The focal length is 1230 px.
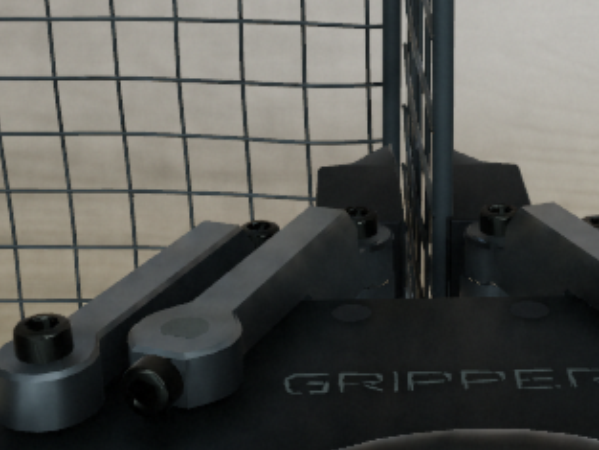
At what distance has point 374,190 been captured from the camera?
183mm

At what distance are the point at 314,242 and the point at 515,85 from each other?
0.171 meters

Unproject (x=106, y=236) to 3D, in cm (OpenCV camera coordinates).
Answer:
(-4.7, 0.3, 30.5)

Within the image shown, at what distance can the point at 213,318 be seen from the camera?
4.89 inches

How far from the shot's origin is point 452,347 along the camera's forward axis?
0.427 ft

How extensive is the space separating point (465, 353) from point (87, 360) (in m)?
0.039

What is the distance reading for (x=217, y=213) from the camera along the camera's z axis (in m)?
0.304

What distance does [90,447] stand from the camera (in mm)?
115

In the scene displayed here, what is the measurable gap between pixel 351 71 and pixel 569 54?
0.055 m

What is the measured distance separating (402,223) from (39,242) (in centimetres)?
15.6

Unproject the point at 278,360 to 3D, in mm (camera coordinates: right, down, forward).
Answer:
(-2, 14, 129)

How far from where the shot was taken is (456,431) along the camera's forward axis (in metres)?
0.092

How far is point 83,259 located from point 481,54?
0.359 feet

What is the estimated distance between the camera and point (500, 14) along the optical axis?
0.302m

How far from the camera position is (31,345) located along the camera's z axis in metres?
0.116

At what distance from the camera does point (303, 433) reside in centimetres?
11.5

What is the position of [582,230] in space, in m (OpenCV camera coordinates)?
(0.033, 0.001, 0.142)
